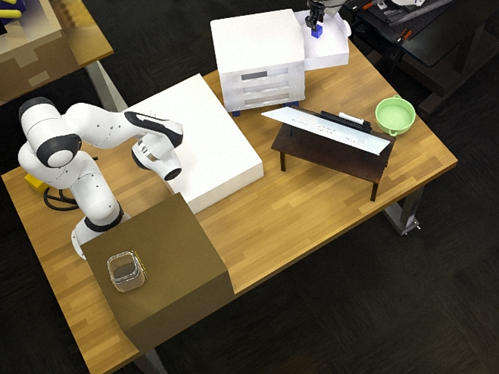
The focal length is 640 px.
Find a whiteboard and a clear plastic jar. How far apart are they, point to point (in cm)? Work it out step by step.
Whiteboard: pixel (299, 117), depth ≈ 222.4 cm
Clear plastic jar: pixel (122, 272), depth ≈ 198.6 cm
Offset in the image plane ≈ 74.3 cm
Depth offset = 222.4 − 198.6 = 23.8 cm
Distance = √(offset in the image plane² + depth offset²) = √(74.3² + 23.8²) = 78.0 cm
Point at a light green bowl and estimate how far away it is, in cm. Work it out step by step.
Pixel: (400, 112)
Edge pixels: (380, 101), (408, 129)
Size in pixels = √((408 − 380)² + (129 − 101)²) = 40 px
Physical size ≈ 15.7 cm
Distance = focal length × physical size / size in pixels = 640 × 15.7 / 40 = 251.2 cm
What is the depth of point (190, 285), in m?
1.962
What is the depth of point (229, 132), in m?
2.430
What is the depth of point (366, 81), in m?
2.684
